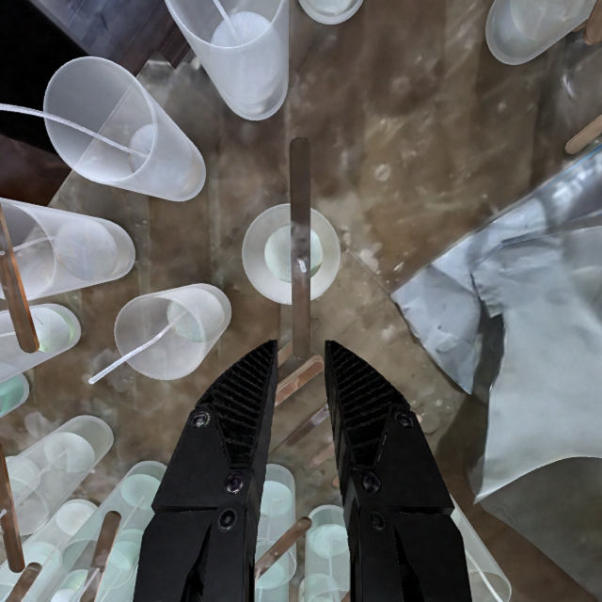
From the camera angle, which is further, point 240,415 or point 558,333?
point 558,333

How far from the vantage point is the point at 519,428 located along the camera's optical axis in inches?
6.09

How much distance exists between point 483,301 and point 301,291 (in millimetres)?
161

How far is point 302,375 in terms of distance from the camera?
212 mm

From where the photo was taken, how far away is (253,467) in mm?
68

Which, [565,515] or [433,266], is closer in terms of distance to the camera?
[433,266]

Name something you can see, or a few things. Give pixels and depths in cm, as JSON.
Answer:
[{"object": "grey plastic sheet", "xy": [447, 313], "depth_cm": 20.5}]

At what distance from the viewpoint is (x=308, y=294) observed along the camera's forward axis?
136 millimetres

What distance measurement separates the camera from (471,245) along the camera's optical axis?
19.2 cm

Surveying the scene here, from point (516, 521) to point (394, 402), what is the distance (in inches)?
11.58

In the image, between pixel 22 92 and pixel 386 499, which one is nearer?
pixel 386 499

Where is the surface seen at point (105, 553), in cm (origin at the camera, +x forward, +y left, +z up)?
(17.7, 14.7, -19.0)

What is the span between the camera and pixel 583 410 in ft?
0.459

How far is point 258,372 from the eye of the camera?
0.330ft

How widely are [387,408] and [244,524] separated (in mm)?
56

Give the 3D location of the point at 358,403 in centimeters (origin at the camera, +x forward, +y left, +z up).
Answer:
(8.9, -2.2, -3.9)

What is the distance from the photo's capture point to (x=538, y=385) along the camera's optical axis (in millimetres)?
161

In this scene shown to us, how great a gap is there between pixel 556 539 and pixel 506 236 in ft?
1.047
